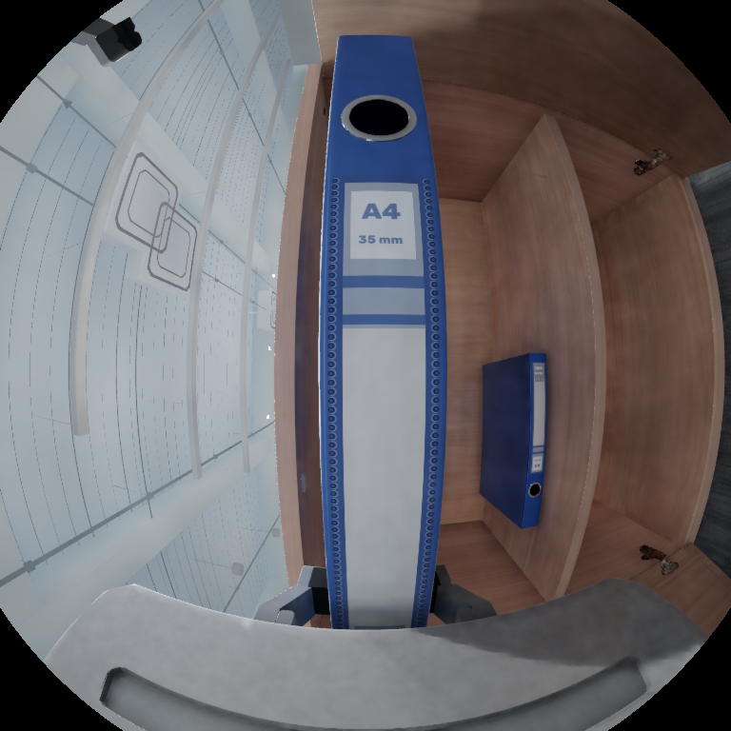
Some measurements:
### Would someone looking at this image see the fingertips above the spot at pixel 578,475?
No.

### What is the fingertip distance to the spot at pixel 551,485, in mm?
It measures 448 millimetres.

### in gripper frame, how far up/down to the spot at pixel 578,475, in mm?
Go 64 millimetres down.

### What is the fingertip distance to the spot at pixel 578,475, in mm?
It measures 398 millimetres.

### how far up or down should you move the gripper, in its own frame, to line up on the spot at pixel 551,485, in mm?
The gripper should go 105 millimetres down.

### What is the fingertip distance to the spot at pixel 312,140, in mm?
It measures 445 millimetres.

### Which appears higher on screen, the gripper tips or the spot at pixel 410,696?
The gripper tips are higher in the 2D image.

